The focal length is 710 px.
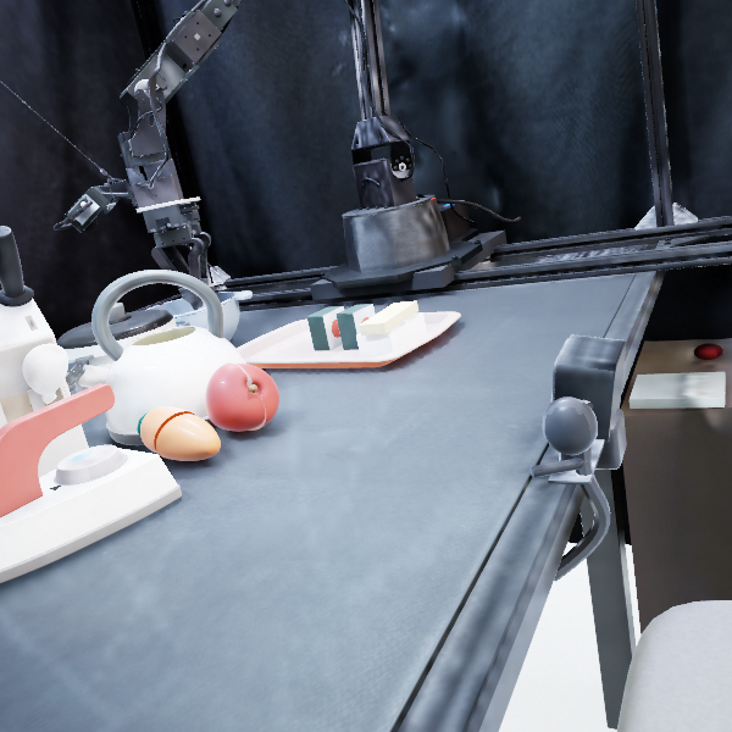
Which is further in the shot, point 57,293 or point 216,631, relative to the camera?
point 57,293

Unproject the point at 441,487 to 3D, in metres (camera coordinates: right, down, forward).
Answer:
(0.040, 0.065, 0.383)

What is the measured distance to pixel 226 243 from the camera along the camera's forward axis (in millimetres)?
1250

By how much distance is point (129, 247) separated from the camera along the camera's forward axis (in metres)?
1.121

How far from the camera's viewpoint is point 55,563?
0.385 meters

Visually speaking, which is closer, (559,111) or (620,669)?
(559,111)

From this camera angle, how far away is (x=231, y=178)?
3.930 ft

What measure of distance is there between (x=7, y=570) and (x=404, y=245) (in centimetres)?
62.0

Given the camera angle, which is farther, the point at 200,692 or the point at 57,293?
the point at 57,293

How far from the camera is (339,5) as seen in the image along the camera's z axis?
1070 millimetres

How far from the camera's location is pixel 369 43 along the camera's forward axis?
0.862 metres

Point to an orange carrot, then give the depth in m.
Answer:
(164, 432), 0.478 m

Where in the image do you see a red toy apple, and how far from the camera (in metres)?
(242, 383), 0.500 metres

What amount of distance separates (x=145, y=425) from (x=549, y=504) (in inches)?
11.14

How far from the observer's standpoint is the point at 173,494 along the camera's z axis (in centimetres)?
43.0

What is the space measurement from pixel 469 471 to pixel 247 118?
2.973ft

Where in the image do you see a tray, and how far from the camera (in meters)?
(264, 348), 0.761 meters

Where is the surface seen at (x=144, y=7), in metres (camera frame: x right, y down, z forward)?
(-0.352, -0.569, 1.131)

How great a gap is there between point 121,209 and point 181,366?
667mm

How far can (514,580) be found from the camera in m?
0.293
